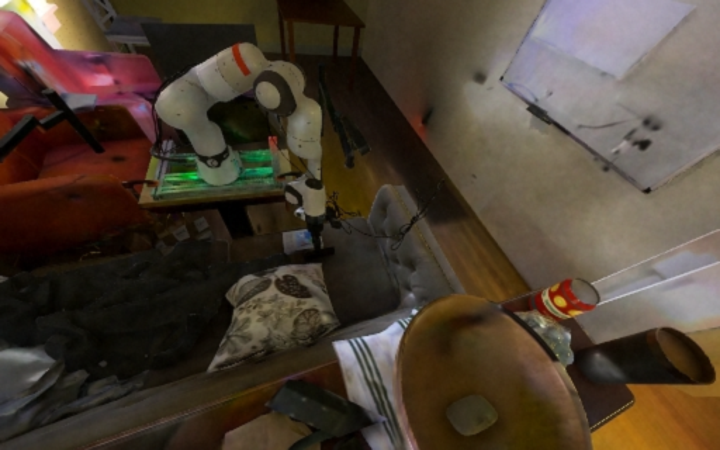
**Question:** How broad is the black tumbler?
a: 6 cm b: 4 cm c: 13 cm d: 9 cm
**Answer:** d: 9 cm

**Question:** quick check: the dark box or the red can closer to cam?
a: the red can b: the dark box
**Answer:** b: the dark box

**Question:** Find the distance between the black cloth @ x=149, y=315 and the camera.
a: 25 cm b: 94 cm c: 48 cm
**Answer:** b: 94 cm

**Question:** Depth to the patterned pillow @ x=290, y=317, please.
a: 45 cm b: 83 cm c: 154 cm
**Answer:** b: 83 cm

